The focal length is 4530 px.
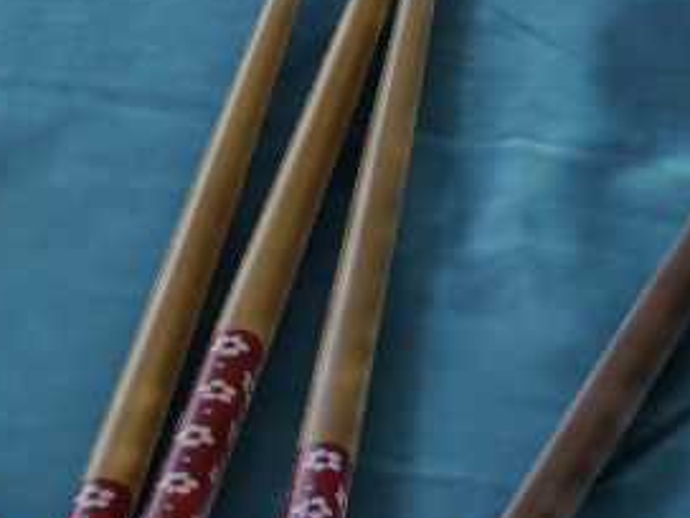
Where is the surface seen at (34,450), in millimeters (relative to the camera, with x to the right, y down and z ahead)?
(-42, 26, 613)

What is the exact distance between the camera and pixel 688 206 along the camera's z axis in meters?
0.670

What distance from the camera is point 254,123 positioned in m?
0.673

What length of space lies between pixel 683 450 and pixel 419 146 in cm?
8.2

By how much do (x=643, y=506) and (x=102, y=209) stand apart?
0.102 metres

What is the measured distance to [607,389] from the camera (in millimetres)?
616

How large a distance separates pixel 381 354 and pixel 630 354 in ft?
0.119

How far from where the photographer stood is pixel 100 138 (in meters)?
0.679

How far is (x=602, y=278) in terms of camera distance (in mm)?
654

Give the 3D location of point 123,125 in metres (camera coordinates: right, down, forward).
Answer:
(-0.033, -0.020, 0.682)

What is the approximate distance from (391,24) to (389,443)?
4.39 inches

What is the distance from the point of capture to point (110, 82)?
0.692m

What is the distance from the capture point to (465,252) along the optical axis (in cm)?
65.7

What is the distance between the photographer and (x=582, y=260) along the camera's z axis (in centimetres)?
65.7

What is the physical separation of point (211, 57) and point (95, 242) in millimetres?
54

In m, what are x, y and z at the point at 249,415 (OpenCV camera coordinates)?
(-0.013, 0.021, 0.622)

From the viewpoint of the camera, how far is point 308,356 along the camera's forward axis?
0.634 meters
